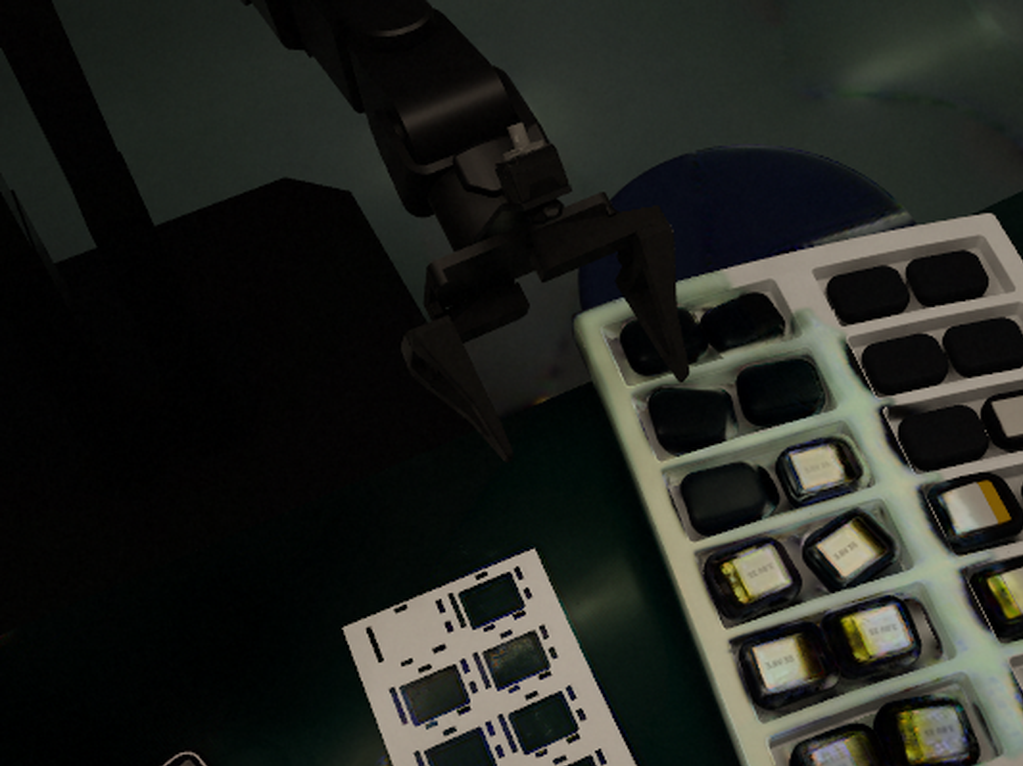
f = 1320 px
Input: For a two-finger grasp, how wide is the open black casing located at [741, 567]?
Options: 3 centimetres | 5 centimetres | 13 centimetres | 8 centimetres
Output: 5 centimetres
